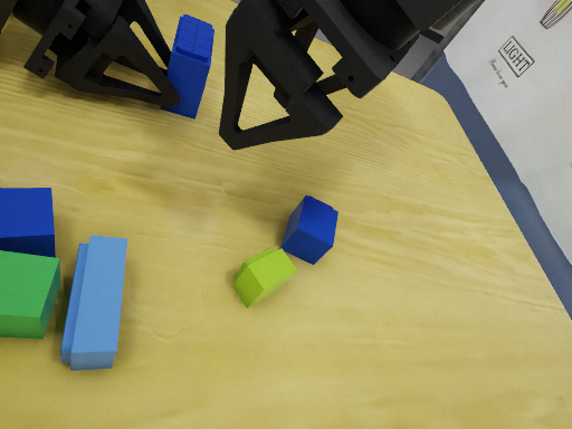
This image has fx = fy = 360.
### How wide must the gripper open to fit around the blue toy brick at column 190, row 56, in centimeters? Round it. Just the number.
3

### Which is closer to where the photo was taken from, the lime green brick at column 263, row 267 or the blue brick at column 314, row 216?
lime green brick

### The length of the lime green brick at column 263, row 267 is what, in centimeters? Round it. Just the number.
4

### Say which is more distant from the camera: the light blue brick at column 97, row 265 or the blue toy brick at column 190, row 56.
blue toy brick

### Give me the longest visible dimension of the light blue brick at column 97, row 265. (Unit: centimeters) Round it. Just the number.
7

